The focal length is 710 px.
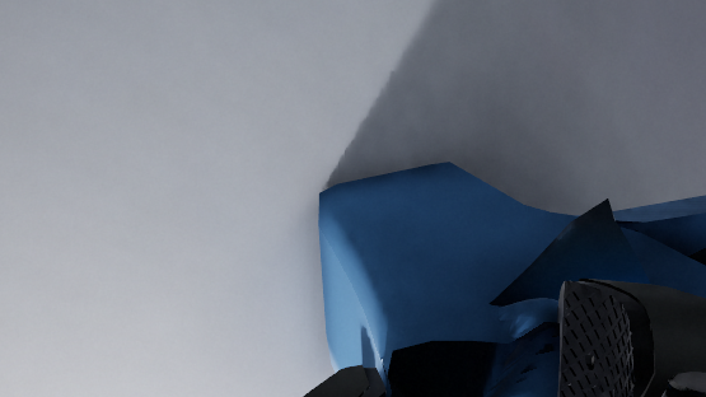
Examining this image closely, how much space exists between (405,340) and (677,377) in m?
0.057

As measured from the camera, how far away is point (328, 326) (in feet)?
0.643

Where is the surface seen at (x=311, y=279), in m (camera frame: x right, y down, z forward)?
(-0.012, 0.023, 0.198)

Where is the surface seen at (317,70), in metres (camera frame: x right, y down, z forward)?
(-0.010, -0.035, 0.197)

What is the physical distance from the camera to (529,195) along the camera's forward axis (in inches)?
8.88

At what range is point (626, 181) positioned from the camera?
24.1 cm

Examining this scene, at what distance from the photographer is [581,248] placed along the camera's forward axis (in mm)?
127

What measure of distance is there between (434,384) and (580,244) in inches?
1.44

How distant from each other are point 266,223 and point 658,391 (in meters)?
0.125

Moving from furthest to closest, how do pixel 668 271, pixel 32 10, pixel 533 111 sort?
pixel 533 111
pixel 32 10
pixel 668 271

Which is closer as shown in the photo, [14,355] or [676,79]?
[14,355]

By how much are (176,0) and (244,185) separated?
5.0 centimetres

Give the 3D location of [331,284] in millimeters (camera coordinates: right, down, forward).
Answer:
(-6, 23, 189)

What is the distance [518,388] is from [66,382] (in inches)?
4.54

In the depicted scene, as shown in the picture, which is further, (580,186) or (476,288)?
(580,186)

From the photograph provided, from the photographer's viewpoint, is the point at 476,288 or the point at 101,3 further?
the point at 101,3

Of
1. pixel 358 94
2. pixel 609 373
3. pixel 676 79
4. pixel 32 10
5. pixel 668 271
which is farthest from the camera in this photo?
pixel 676 79

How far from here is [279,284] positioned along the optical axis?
195 millimetres

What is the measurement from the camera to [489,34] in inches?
8.59

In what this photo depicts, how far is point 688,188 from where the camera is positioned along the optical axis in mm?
252

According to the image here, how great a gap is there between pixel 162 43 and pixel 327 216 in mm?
61

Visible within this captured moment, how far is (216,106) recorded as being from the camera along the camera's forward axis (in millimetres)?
187

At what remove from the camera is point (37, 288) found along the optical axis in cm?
17.2
